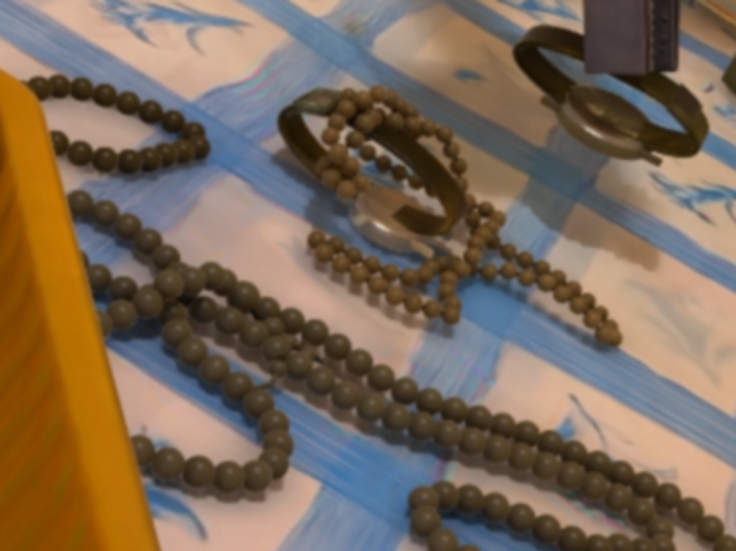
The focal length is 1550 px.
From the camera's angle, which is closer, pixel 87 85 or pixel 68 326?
pixel 68 326

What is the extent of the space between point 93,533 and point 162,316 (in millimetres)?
167

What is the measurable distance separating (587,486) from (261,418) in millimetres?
105

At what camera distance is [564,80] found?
0.588 metres

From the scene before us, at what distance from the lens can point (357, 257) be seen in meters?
0.517

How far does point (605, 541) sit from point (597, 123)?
184 mm

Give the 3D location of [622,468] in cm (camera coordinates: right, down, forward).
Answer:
(7.8, 5.9, 47.8)

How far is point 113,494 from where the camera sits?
293mm

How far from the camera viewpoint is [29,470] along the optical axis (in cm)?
31.2

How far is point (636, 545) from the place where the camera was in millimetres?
451

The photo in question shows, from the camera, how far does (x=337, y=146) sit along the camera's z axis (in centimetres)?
51.3

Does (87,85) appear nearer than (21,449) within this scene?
No

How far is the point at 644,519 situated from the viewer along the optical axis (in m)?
0.466

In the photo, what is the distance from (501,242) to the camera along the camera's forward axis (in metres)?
0.563

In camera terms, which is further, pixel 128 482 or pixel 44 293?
pixel 44 293

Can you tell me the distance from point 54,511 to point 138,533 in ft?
0.072

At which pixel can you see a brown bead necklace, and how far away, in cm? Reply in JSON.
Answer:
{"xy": [614, 336], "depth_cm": 54.5}

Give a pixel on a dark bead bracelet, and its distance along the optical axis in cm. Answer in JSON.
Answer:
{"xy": [177, 152], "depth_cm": 52.0}

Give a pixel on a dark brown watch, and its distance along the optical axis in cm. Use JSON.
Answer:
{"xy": [406, 226], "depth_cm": 53.8}

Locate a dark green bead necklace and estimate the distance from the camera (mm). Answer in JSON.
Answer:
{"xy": [277, 445], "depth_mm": 421}

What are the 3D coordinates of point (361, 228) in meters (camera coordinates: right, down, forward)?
(-0.002, -0.016, 0.537)
